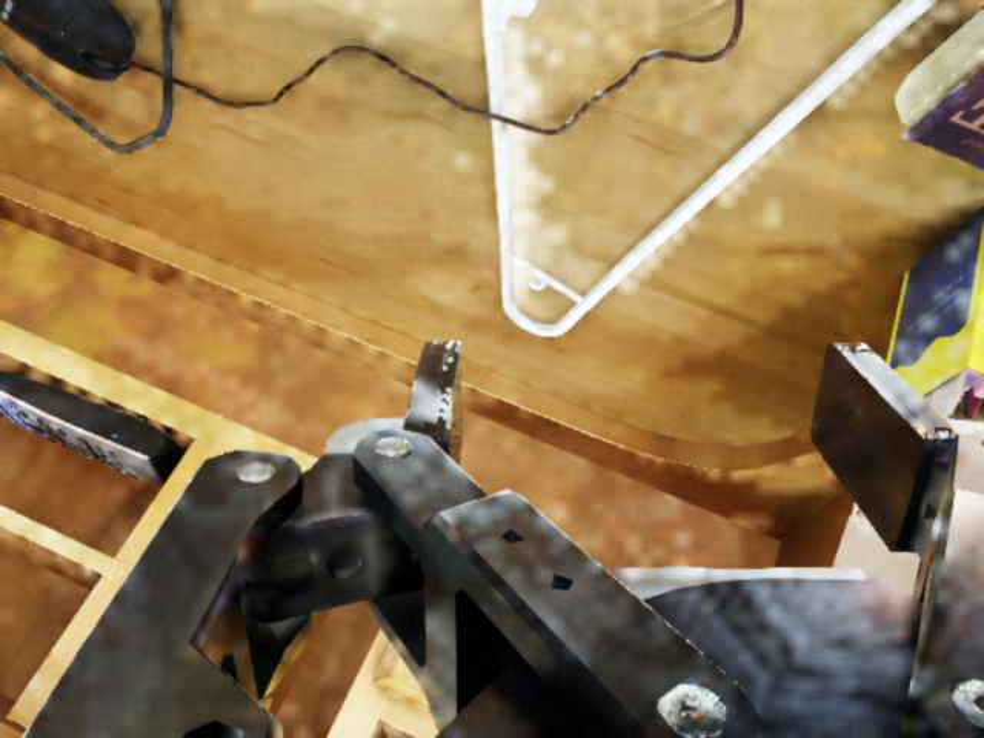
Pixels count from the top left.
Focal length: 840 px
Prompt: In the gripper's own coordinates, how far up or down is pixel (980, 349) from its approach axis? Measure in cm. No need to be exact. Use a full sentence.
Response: For the arm to point straight at pixel (980, 349), its up/down shift in gripper coordinates is 5 centimeters down.

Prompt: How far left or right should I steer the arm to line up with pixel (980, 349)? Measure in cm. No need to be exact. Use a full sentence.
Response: Laterally, pixel (980, 349) lies away from the gripper tips by 14 centimeters to the right.

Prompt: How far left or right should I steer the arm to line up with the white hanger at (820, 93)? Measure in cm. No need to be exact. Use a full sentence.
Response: Laterally, the white hanger at (820, 93) lies away from the gripper tips by 10 centimeters to the right.

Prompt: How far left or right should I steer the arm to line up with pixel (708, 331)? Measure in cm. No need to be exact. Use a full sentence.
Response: Laterally, pixel (708, 331) lies away from the gripper tips by 10 centimeters to the right.

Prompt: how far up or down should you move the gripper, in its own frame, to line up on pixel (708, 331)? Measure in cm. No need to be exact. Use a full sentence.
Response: In the gripper's own frame, the vertical correction needed to align with pixel (708, 331) is 11 centimeters down.

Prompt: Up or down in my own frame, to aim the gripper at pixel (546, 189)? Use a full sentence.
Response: For pointing at pixel (546, 189), the required vertical shift in the tool frame is down.

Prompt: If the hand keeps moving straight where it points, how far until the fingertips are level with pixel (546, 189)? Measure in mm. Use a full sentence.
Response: To be level with pixel (546, 189), the gripper must still advance 272 millimeters.

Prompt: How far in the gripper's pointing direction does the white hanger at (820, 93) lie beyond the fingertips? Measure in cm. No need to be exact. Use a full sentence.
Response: Counting only the direction the gripper points, the white hanger at (820, 93) is ahead of the jaw tips by 17 centimeters.

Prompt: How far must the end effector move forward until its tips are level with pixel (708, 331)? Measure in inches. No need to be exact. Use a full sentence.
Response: In the pointing direction, the distance still to close between the jaws and pixel (708, 331) is 11 inches.

